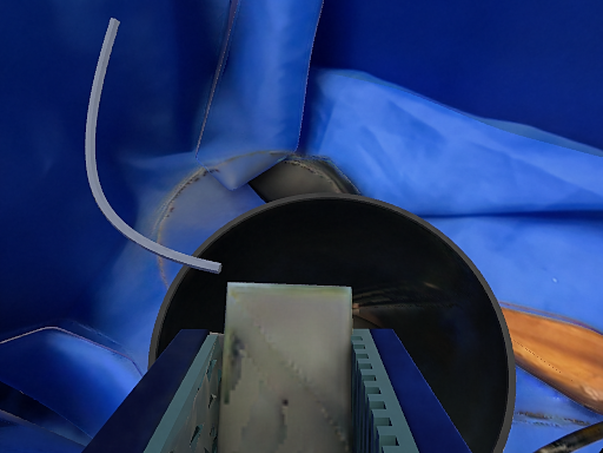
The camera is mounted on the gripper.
Question: What's the camera's distance to the point at (213, 322)?
Answer: about 7.2 inches

Question: How much distance separates the camera from the point at (470, 386)?
Answer: about 6.3 inches

Question: Give the depth of the point at (433, 296) relative to the camera.
Answer: about 7.0 inches

